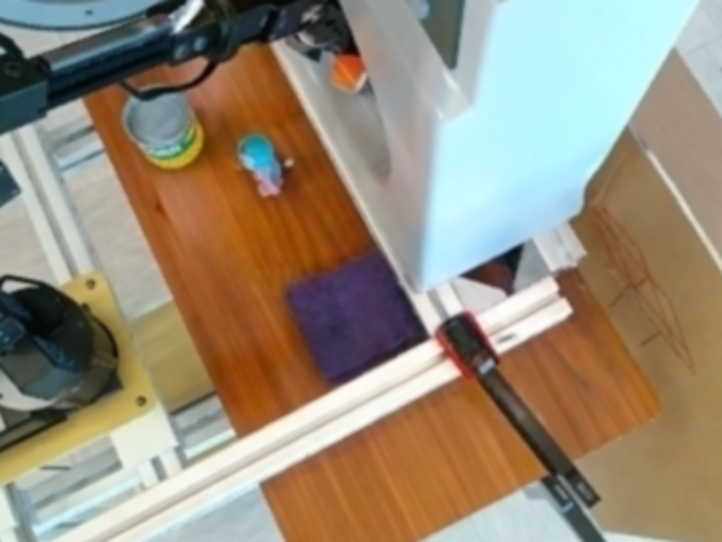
Operator: Please determine how far apart the purple towel at (342, 326) and the spot at pixel (361, 92) are.
A. 10.1 cm
B. 21.5 cm
C. 45.7 cm
D. 4.7 cm
Robot: B
Operator: Tell me how far into the scene the spot at pixel (720, 413) sits, measured from the camera.
A. 126.3 cm
B. 71.2 cm
Robot: B
Operator: Let me know the depth of the spot at pixel (350, 472).
A. 72.8 cm
B. 36.8 cm
C. 284.0 cm
D. 143.8 cm
Robot: A
Operator: How far is the spot at pixel (361, 92) from where the picture was taken?
A. 158.1 cm
B. 72.1 cm
Robot: B
Operator: Could you estimate how far the purple towel at (342, 326) is from the camera?
A. 118.3 cm
B. 75.1 cm
Robot: B
Operator: Tell me how far into the scene the spot at pixel (411, 516) sits, measured from the camera.
A. 71.4 cm
B. 130.1 cm
C. 39.2 cm
D. 21.5 cm
Robot: A
Operator: the depth at the spot at pixel (518, 460)?
A. 48.3 cm
B. 72.3 cm
Robot: B
